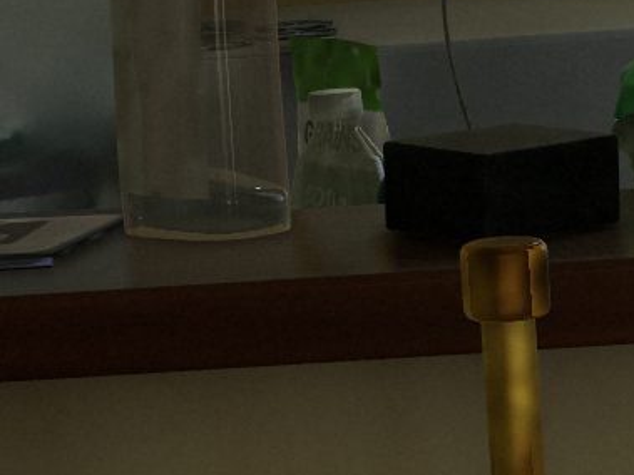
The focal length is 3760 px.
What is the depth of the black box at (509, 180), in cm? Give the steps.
Physical size ≈ 12.3 cm
Endpoints: (378, 191), (618, 172)
Apparent size = √((618 - 378)² + (191 - 172)²) = 241 px
Depth = focal length · physical size / apparent size = 3760 · 12.3 / 241 = 191.9 cm
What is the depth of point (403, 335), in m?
1.763
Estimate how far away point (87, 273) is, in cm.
182.5
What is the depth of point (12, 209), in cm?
414.7
